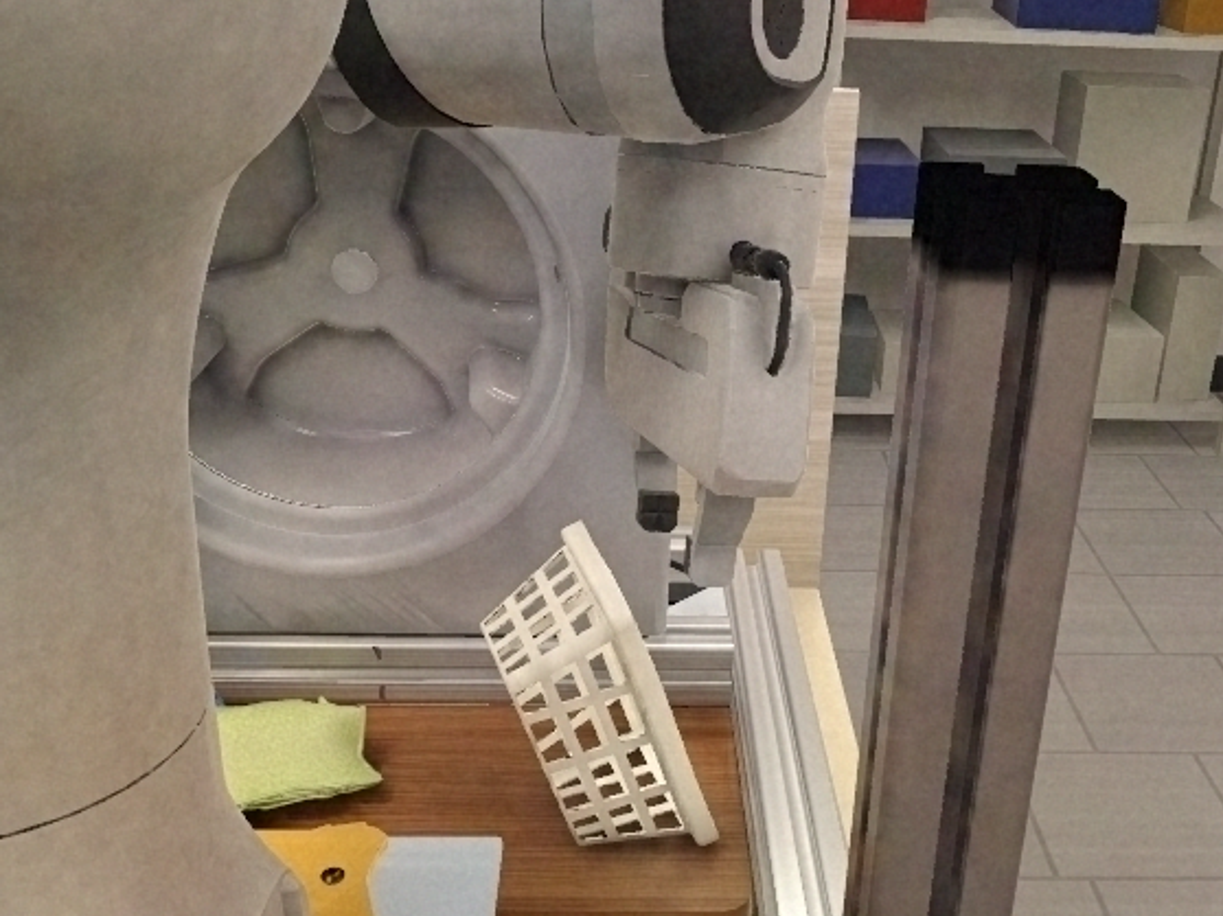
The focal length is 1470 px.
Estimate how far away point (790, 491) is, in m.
0.551
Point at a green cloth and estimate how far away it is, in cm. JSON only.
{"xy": [299, 741], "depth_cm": 73.3}
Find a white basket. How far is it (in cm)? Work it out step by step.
Pixel: (619, 647)
Endpoints: (534, 573), (652, 837)
Apparent span = sqrt((652 - 534)^2 + (837 - 573)^2) = 289 px
Physical span: about 14.0 cm
Distance from the camera = focal length * physical span / apparent span = 1470 * 14.0 / 289 = 71.2 cm
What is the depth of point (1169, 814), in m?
2.203
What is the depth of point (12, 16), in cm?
20.3
